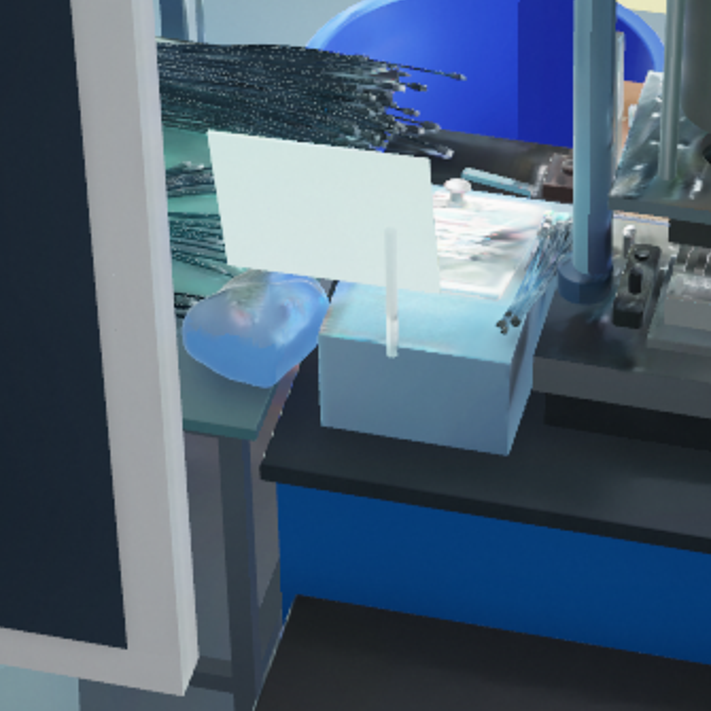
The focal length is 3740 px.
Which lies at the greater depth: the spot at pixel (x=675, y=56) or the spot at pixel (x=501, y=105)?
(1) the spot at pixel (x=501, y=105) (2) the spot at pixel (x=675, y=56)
(1)
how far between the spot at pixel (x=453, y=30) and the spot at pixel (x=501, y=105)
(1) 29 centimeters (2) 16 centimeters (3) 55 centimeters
(2)
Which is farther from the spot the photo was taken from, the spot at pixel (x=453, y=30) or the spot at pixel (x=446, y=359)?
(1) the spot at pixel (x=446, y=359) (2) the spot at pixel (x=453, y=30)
(2)
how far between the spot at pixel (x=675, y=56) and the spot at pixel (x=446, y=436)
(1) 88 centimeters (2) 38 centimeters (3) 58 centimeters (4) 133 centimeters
(3)
